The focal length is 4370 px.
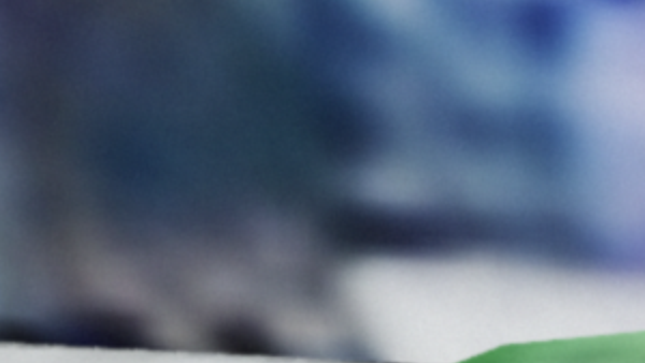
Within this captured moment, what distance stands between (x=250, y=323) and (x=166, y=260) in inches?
0.43

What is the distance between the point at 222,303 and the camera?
457 millimetres

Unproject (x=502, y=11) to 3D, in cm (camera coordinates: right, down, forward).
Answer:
(1.8, -1.7, 43.2)

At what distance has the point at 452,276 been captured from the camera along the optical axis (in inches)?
17.64

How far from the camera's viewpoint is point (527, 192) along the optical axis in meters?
0.441

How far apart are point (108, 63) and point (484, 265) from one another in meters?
0.044

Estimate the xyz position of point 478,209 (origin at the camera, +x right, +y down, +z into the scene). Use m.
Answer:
(0.016, 0.003, 0.443)

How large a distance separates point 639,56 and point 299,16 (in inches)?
1.37

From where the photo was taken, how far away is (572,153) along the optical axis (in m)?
0.437

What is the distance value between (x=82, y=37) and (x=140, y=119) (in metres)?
0.011

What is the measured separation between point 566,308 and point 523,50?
29 millimetres

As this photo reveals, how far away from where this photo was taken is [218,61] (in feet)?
1.454

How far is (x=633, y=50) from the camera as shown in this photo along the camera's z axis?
430 millimetres

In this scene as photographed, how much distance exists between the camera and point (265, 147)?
1.465 ft

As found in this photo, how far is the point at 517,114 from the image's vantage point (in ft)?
1.433

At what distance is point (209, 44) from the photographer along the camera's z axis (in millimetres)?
443

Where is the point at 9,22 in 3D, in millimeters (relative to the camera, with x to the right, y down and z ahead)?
(-32, -16, 448)
